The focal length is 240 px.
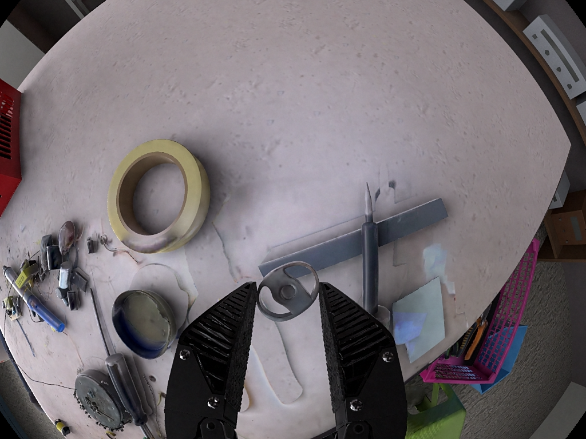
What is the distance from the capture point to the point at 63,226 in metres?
0.18

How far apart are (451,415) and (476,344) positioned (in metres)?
0.35

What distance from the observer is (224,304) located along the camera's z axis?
0.11 meters

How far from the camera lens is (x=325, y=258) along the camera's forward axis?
0.598 feet

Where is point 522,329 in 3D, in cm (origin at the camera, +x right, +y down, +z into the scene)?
(90.1, 43.2, 56.5)

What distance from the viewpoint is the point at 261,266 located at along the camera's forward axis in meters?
0.18

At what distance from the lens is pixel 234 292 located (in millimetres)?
118

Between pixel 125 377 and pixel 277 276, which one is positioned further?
pixel 125 377

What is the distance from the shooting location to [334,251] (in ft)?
0.60

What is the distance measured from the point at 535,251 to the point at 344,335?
70.3 cm

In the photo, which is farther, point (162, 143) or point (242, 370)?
point (162, 143)

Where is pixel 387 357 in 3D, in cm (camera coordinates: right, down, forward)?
(3.8, 5.5, 8.0)

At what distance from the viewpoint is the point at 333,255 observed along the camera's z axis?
0.18 m

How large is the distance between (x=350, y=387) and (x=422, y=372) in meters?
0.51

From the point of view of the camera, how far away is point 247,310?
0.11m

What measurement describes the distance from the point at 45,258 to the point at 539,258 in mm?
2081

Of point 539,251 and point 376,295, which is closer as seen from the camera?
point 376,295
